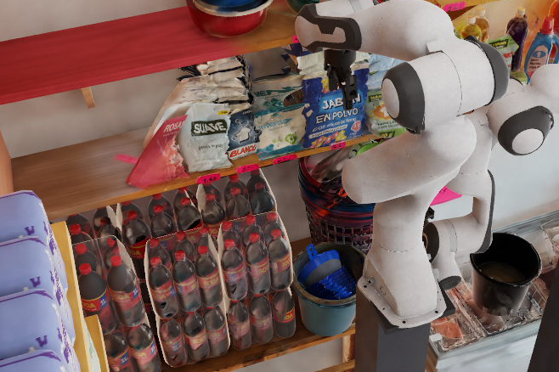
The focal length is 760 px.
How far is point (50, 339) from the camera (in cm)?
104.2
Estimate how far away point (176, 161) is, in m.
2.086
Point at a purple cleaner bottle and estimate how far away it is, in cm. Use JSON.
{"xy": [519, 24], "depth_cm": 229.5}
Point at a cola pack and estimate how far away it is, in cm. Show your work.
Location: (188, 262)
Edge pixels: (174, 233), (194, 311)
Span in the image = √((194 − 174)² + (311 − 233)²) = 81 px
Real span ≈ 24.9 cm
Depth = focal length × real span / span in the image = 760 × 24.9 / 81 = 233.6 cm
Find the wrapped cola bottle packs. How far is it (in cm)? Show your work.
Location: (260, 266)
Edge pixels: (247, 216), (262, 294)
Span in the image = √((262 − 247)² + (294 − 216)²) = 79 px
Real span ≈ 25.2 cm
Depth = focal length × real span / span in the image = 760 × 25.2 / 79 = 242.4 cm
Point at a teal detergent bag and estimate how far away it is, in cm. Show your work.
Location: (267, 93)
Edge pixels: (277, 73), (277, 116)
Span in the image = 116 − 73 = 43 px
Real span ≈ 12.1 cm
Depth = focal length × real span / span in the image = 760 × 12.1 / 43 = 213.9 cm
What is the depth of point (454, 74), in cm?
122.0
